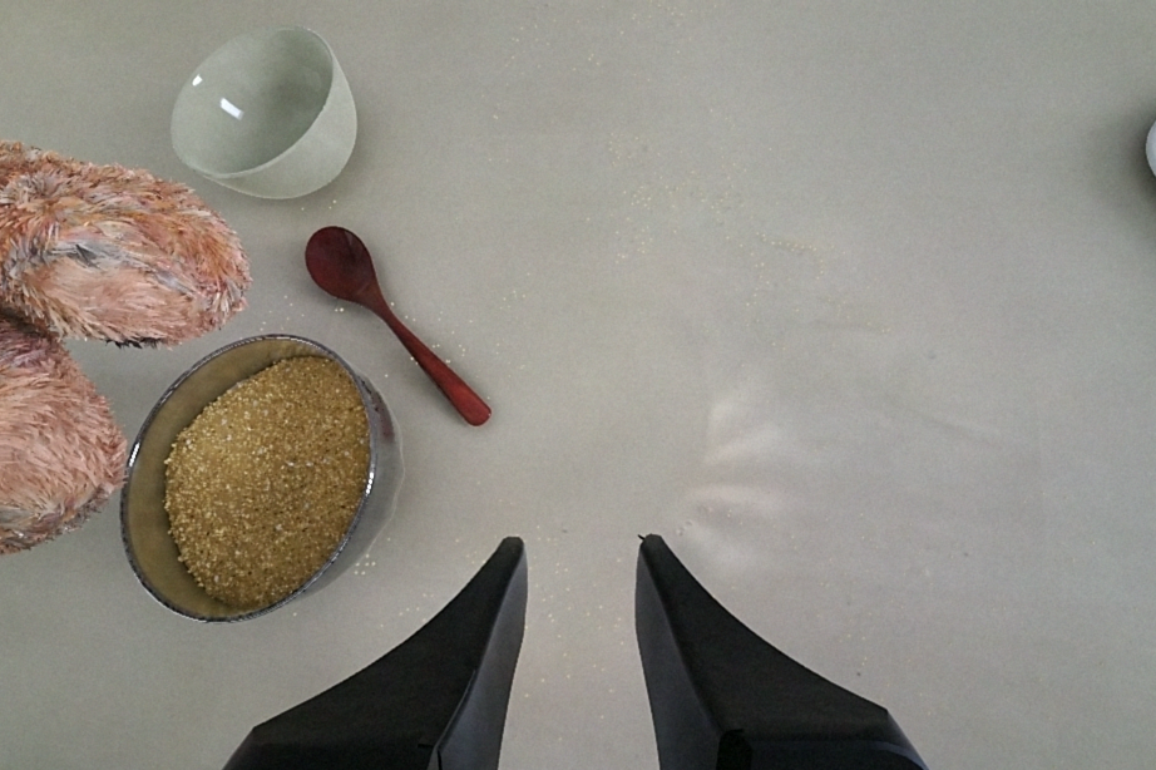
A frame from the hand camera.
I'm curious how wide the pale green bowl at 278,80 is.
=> 12.0 centimetres.
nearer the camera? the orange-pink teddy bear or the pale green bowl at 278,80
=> The orange-pink teddy bear.
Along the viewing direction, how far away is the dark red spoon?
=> 32.5 centimetres.
